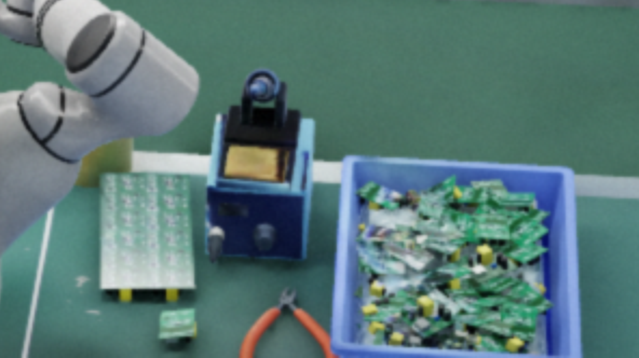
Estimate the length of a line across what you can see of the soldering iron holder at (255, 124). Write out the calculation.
True size ≈ 8.4 cm
Opposite edges: (224, 125), (299, 136)
Size in the image = √((299 - 224)² + (136 - 125)²) = 76 px
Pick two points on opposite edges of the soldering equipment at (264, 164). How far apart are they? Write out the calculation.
True size ≈ 6.4 cm
Opposite edges: (227, 162), (286, 166)
Size in the image = √((286 - 227)² + (166 - 162)²) = 59 px
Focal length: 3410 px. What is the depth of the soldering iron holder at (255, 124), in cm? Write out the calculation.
Distance = focal length × true size / size in the image = 3410 × 8.4 / 76 = 376.9 cm
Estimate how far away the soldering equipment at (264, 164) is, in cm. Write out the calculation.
Distance = focal length × true size / size in the image = 3410 × 6.4 / 59 = 369.9 cm
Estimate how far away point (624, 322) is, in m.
3.587
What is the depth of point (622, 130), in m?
3.934
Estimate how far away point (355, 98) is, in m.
4.002
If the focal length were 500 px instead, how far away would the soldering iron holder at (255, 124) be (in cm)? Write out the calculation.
Distance = focal length × true size / size in the image = 500 × 8.4 / 76 = 55.3 cm
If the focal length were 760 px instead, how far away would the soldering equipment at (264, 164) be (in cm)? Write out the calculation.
Distance = focal length × true size / size in the image = 760 × 6.4 / 59 = 82.4 cm
